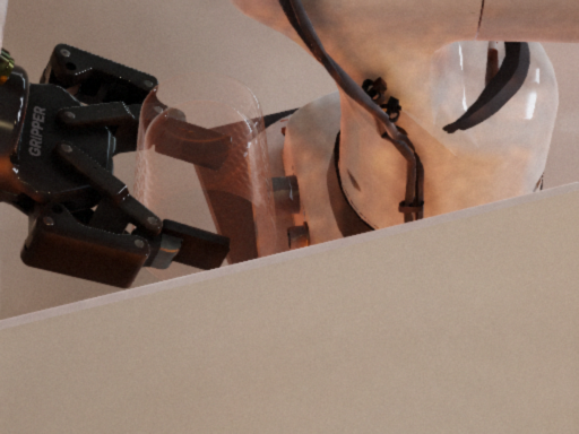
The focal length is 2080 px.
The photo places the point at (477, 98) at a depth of 1023 mm.
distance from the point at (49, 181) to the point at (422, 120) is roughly 190 mm
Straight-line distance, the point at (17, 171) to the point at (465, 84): 226 mm.
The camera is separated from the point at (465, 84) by 1021 mm.
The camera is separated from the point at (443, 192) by 1052 mm.
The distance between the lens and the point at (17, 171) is 1036 mm.
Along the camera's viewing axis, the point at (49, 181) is 1041 mm out.
